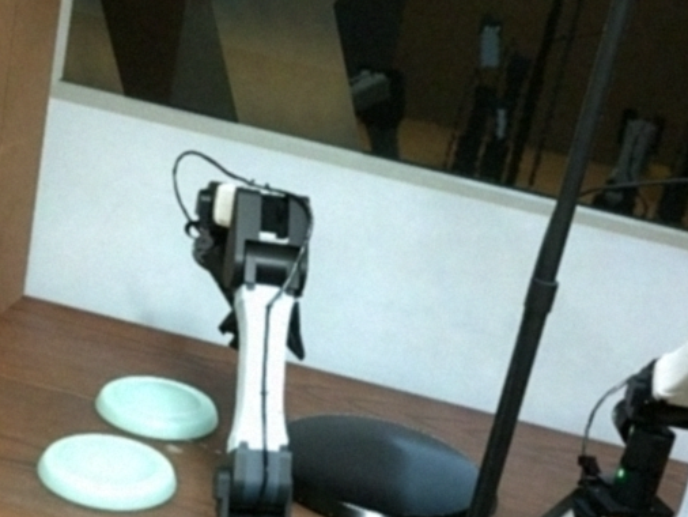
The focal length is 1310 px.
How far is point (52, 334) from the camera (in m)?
2.179
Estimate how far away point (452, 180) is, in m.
2.137
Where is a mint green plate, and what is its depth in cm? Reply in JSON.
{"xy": [93, 479], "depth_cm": 169.8}
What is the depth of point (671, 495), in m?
2.088
